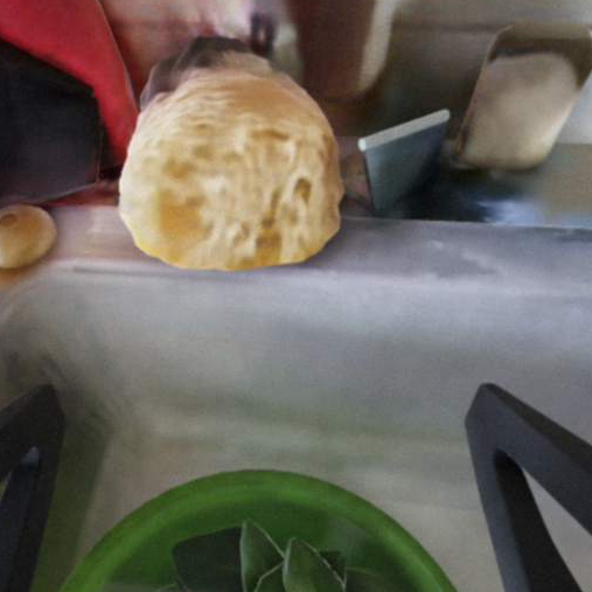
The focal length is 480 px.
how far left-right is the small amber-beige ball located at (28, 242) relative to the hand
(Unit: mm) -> left 97 mm
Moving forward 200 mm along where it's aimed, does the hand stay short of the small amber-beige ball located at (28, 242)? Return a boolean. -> false
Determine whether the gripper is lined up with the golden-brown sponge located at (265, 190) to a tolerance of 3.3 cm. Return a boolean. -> true
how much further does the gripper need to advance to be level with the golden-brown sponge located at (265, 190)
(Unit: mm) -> around 78 mm
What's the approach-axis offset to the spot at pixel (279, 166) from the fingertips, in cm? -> around 7.9 cm
